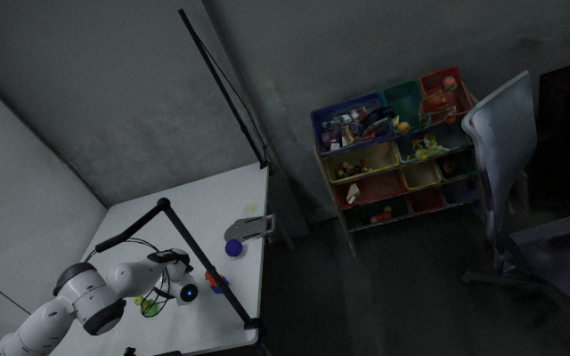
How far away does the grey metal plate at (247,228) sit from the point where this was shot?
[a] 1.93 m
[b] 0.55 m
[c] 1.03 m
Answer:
a
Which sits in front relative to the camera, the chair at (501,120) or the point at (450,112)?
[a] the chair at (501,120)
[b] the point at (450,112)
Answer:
a
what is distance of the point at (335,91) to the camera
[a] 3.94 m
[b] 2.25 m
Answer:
b
